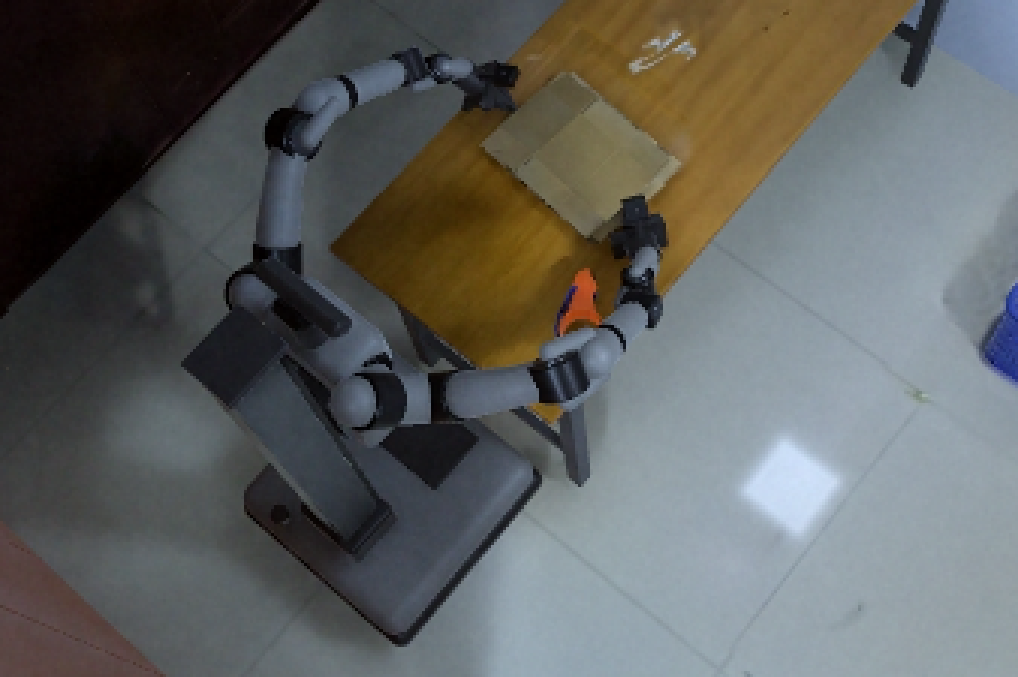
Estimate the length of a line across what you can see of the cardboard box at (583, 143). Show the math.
Actual span ≈ 23.0 cm
Edges: (538, 195), (614, 109)
Span in pixels = √((614 - 538)² + (195 - 109)²) = 115 px
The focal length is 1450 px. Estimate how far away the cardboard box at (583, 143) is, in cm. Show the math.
Distance = focal length × actual span / span in pixels = 1450 × 23.0 / 115 = 290.0 cm
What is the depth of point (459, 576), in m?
3.152
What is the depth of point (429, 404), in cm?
240.2
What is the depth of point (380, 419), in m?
2.308
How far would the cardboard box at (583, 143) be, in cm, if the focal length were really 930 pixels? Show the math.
Distance = focal length × actual span / span in pixels = 930 × 23.0 / 115 = 186.0 cm
